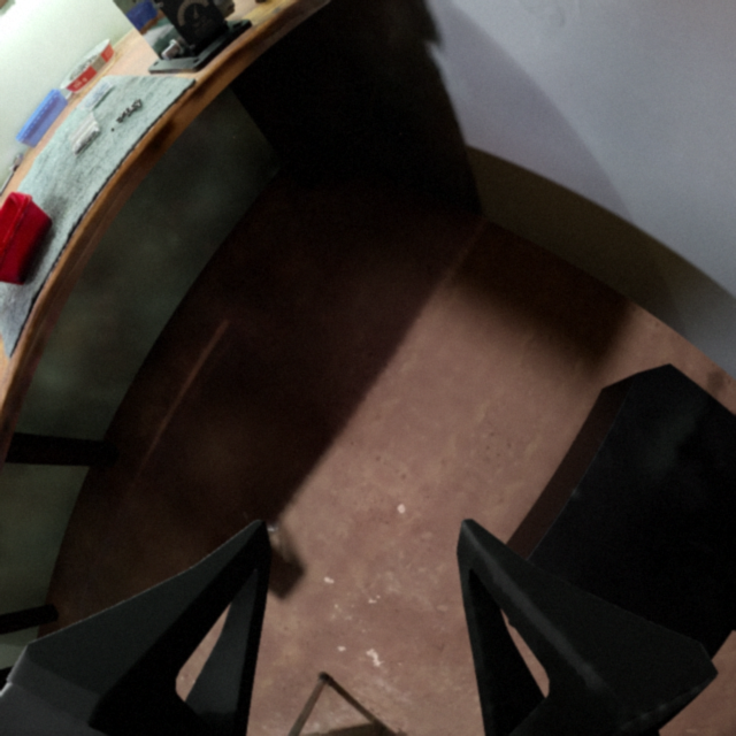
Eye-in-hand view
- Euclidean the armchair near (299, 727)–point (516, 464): 85.8cm
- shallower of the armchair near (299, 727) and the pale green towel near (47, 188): The pale green towel
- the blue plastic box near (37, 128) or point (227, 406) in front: The blue plastic box near (37, 128)
